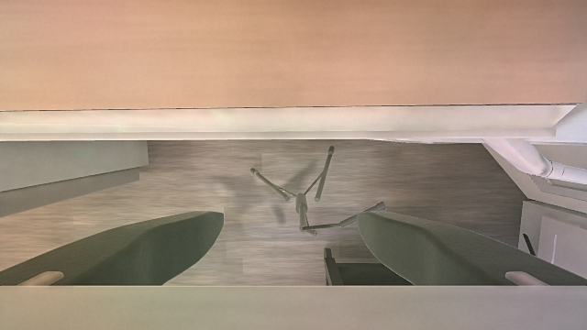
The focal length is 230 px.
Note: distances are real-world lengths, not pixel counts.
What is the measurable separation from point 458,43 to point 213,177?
1.005 metres

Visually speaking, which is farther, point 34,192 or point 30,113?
point 34,192

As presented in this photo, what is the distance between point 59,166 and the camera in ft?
2.099

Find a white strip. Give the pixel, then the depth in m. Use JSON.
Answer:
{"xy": [401, 135], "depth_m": 0.168}

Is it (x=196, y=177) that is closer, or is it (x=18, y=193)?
(x=18, y=193)

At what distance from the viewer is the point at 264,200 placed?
1.043 m

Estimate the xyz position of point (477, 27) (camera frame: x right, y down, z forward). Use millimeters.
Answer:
(116, -86, 147)

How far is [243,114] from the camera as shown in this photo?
15.9 centimetres

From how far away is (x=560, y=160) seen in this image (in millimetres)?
758

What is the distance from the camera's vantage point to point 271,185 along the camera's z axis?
0.804m

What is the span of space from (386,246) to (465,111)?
118mm

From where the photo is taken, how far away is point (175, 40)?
0.492 feet

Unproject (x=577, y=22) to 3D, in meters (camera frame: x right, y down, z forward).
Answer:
(0.178, -0.089, 0.146)

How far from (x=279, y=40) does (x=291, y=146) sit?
86.5cm

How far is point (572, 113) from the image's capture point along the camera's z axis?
162mm

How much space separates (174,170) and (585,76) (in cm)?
113.5

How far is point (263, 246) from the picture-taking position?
1.067m

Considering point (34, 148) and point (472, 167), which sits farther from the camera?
point (472, 167)
